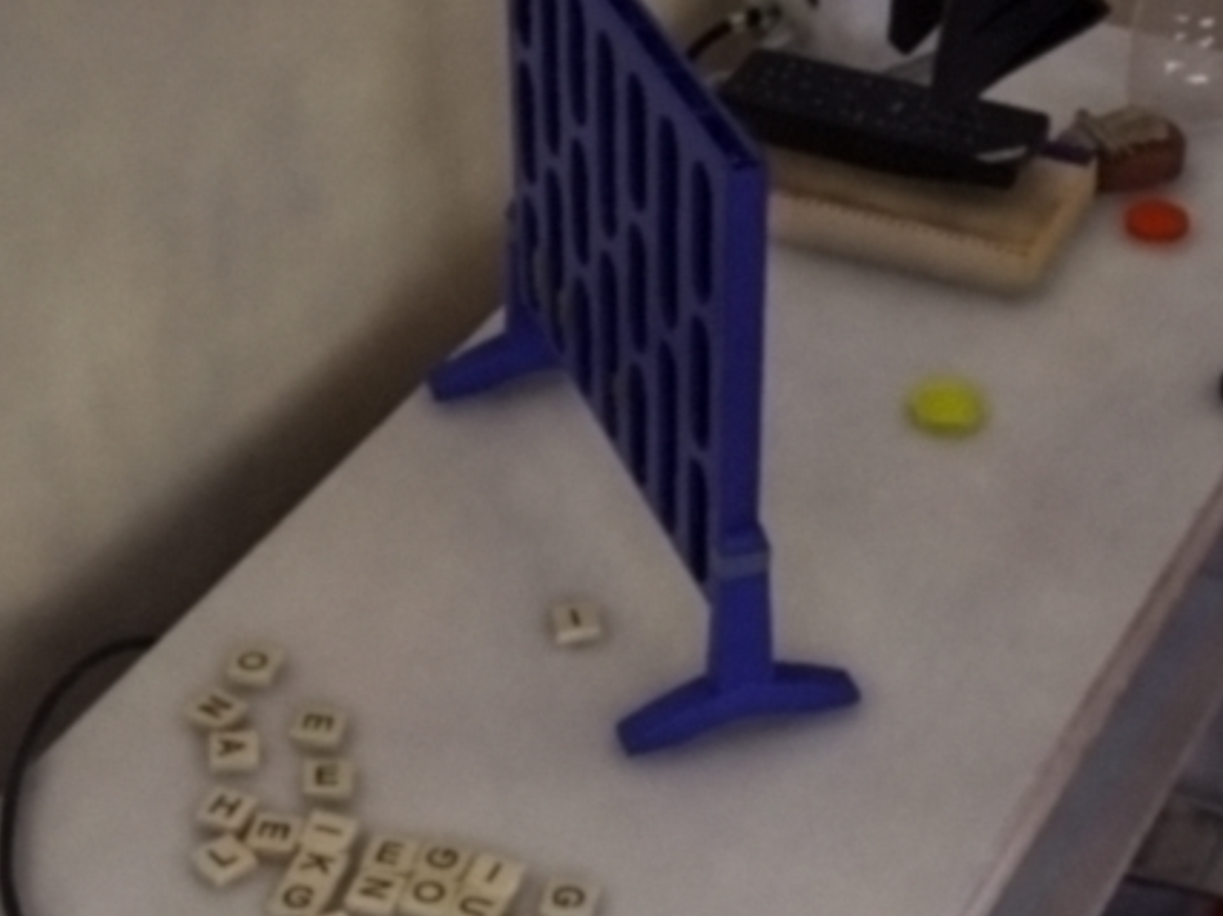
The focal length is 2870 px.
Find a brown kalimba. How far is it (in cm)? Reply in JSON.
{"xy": [1149, 159], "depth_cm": 146.1}
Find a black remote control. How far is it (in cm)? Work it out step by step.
Pixel: (994, 153)
Edge pixels: (720, 86), (1033, 159)
Size in pixels = √((1033 - 720)² + (159 - 86)²) = 321 px
Real size ≈ 16.4 cm
Distance from the camera = focal length · real size / size in pixels = 2870 · 16.4 / 321 = 146.6 cm
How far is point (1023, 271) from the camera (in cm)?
138.4
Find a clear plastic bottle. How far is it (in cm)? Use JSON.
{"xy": [1181, 78], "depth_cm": 148.9}
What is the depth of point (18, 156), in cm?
111.3
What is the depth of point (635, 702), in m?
1.165
